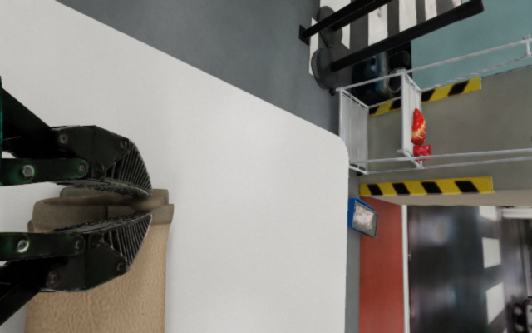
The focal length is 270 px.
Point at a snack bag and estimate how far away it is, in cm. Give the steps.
Position in the image: (420, 135)
Opposite edges: (418, 144), (420, 111)
Size in pixels = sqrt((420 - 418)**2 + (144 - 111)**2) = 33 px
Physical size ~ 20.8 cm
Depth = focal length * physical size / size in pixels = 270 * 20.8 / 33 = 170.2 cm
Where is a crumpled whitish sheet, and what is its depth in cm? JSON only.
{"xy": [362, 220], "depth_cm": 190.8}
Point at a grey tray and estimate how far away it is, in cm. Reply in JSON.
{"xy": [366, 231], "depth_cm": 191.6}
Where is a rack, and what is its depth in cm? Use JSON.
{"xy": [351, 127], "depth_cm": 194.1}
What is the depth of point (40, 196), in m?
0.197
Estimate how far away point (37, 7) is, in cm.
20.6
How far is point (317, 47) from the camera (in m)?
1.887
